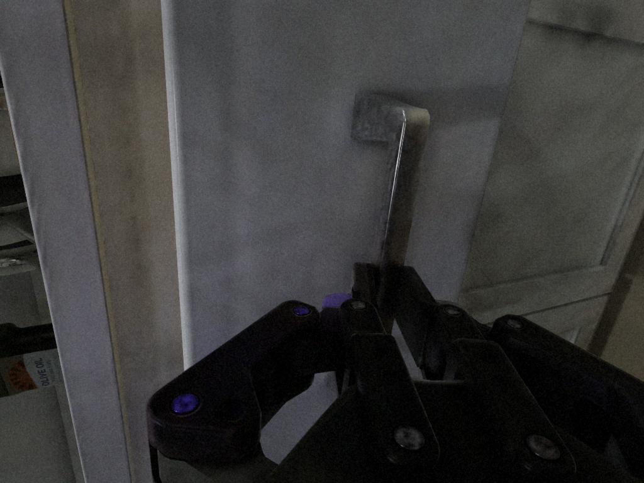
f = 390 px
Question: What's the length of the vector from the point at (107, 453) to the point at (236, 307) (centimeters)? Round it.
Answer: 29

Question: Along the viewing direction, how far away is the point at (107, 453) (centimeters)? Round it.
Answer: 35

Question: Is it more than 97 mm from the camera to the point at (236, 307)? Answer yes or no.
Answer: yes

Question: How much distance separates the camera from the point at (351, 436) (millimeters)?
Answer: 82

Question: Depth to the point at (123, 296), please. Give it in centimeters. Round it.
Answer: 35

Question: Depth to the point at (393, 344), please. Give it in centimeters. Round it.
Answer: 10

